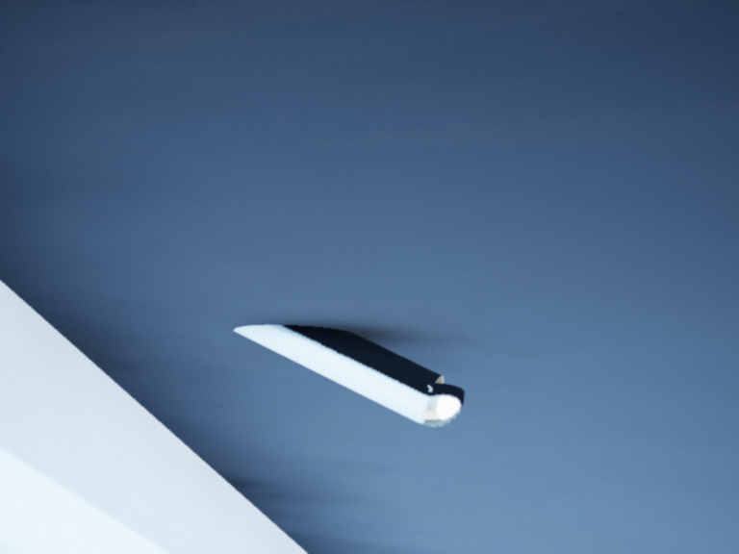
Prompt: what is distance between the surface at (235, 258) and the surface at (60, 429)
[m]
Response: around 0.158 meters

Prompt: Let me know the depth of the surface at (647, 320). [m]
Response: around 0.586 meters

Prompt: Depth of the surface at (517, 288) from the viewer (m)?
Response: around 0.564 meters

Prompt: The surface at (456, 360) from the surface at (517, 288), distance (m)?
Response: around 0.099 meters

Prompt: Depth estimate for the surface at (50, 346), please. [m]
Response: around 0.660 meters

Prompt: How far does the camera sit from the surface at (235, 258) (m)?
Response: around 0.560 meters

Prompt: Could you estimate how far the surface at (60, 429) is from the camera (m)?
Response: around 0.674 meters

